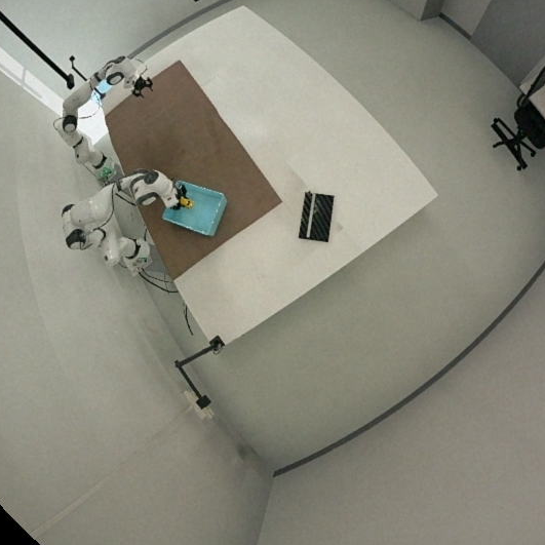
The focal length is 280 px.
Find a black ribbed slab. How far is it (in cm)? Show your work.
Location: (322, 205)
Edges: (313, 240), (319, 194)
Apparent span = sqrt((319 - 313)^2 + (240 - 194)^2) = 46 px
Physical span ≈ 25.7 cm
Depth = focal length * physical span / apparent span = 280 * 25.7 / 46 = 156.4 cm
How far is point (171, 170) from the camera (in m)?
1.58
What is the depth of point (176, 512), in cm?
83.5
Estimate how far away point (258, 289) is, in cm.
144.1
